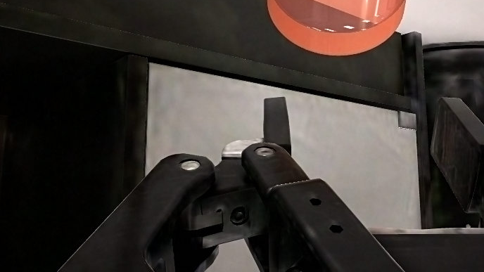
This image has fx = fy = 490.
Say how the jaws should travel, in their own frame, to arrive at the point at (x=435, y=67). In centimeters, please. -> 14.6 to the right; 9.3 down; 33.8 forward
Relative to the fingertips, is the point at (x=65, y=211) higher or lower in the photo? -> lower
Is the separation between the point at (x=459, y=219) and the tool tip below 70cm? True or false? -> true
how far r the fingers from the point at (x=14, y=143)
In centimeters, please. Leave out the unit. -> 37.8
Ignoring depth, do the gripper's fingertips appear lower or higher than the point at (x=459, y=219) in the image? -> higher
